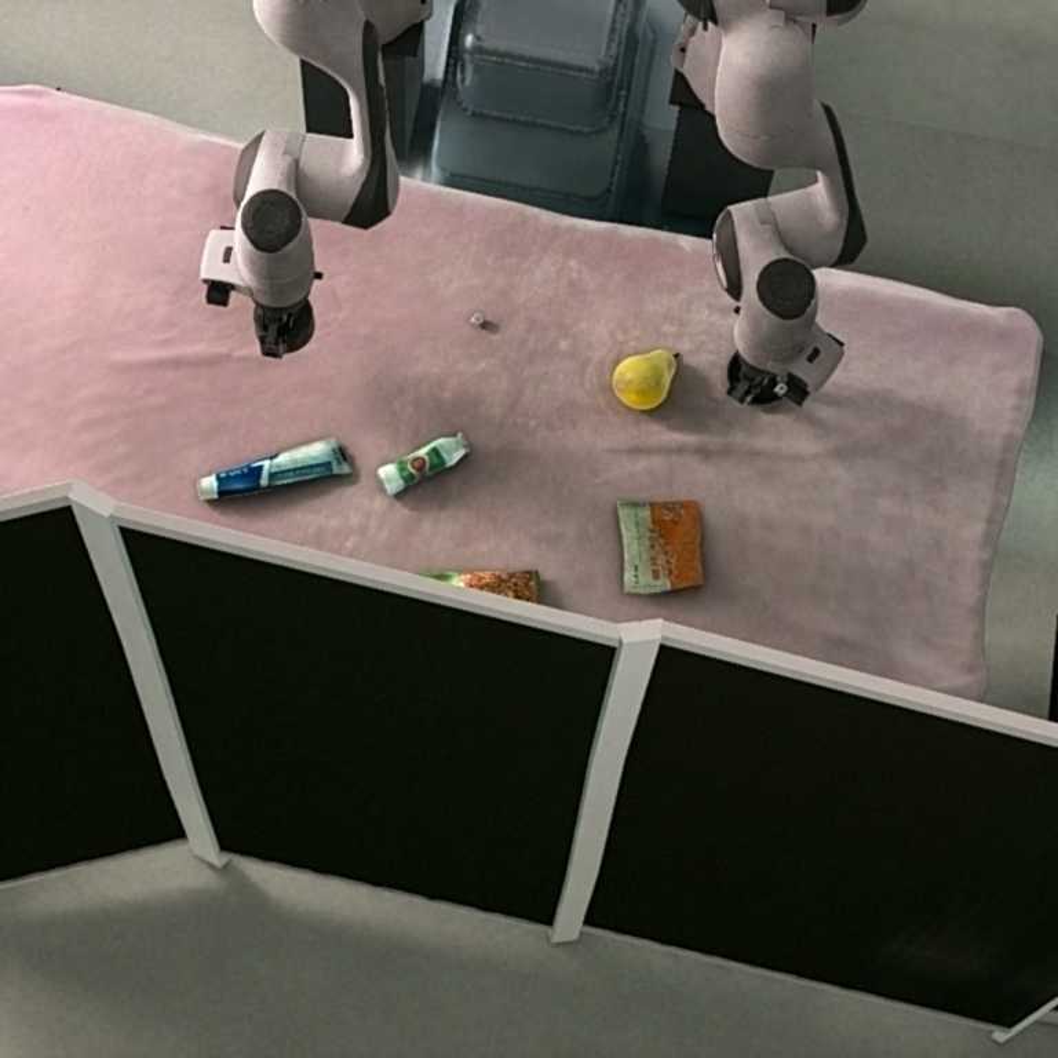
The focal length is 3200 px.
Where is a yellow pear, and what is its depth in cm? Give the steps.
Pixel: (650, 389)
Endpoints: (632, 407), (651, 352)
Span in pixels = sqrt((651 - 632)**2 + (407 - 352)**2) = 58 px
Physical span ~ 7.2 cm
Depth = focal length * physical span / span in pixels = 3200 * 7.2 / 58 = 397.2 cm
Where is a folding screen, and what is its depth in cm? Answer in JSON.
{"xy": [219, 747], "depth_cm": 379.0}
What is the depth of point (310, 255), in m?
3.66
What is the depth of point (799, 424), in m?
4.01
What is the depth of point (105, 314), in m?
4.02
